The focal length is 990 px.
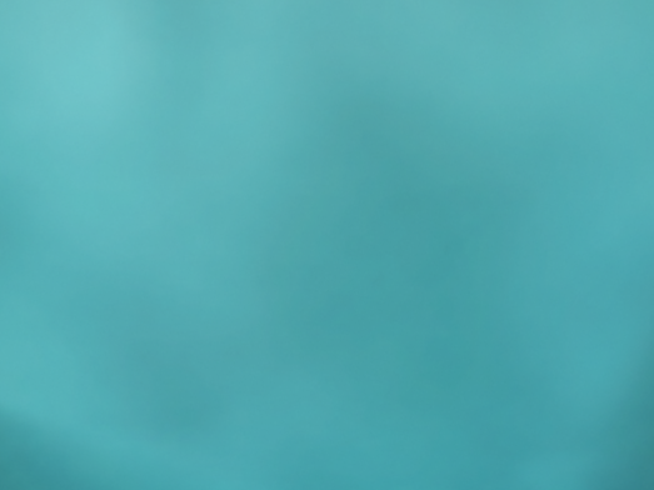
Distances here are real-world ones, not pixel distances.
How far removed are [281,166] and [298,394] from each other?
1.9 cm

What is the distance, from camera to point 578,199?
67mm

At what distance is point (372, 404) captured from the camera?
0.074 meters

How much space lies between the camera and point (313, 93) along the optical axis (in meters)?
0.062

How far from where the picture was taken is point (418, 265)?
69 mm

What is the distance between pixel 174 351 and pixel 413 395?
0.018 m

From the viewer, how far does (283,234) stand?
0.067 metres

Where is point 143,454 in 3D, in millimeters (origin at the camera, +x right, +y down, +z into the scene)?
(-14, 16, 76)

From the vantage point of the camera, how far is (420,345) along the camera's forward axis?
72 millimetres

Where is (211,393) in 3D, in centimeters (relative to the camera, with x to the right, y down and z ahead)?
(-0.9, 1.1, 7.3)

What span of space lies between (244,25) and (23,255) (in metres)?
0.022

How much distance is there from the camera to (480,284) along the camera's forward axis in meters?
0.070

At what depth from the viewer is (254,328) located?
2.77 inches

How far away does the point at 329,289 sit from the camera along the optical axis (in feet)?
0.227

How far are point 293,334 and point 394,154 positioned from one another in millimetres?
15

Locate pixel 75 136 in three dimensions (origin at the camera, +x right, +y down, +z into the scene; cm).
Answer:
(-1.6, -0.7, 6.2)
